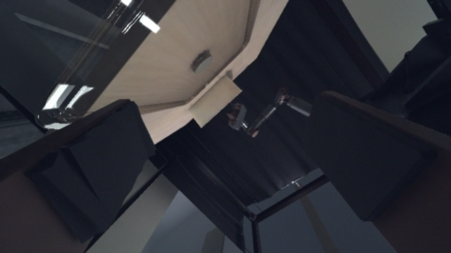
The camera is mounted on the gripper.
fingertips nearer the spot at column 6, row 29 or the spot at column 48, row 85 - The spot at column 48, row 85.
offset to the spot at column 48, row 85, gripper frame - 19 cm left / 1 cm down / 11 cm forward.
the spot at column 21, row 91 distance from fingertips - 26 cm.
